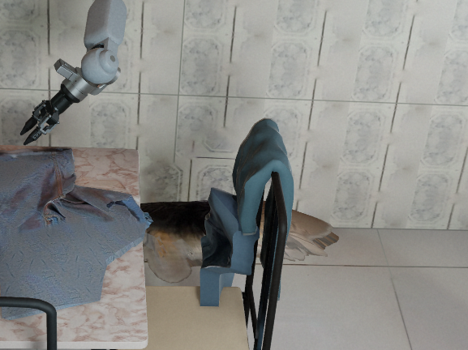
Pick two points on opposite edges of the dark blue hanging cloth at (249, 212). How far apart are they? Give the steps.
Real size ~ 43.4 cm
Opposite edges: (238, 273), (266, 118)
Size in pixels = sqrt((266 - 238)**2 + (273 - 118)**2) = 158 px
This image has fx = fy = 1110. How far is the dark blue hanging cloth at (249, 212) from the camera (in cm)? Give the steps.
Distance = focal length * real size / size in pixels = 1110 * 43.4 / 158 = 304.9 cm
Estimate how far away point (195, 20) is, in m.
3.668
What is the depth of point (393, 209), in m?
4.230
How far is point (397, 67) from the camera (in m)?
3.859
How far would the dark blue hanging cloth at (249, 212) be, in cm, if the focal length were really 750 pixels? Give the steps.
Distance = focal length * real size / size in pixels = 750 * 43.4 / 158 = 206.0 cm
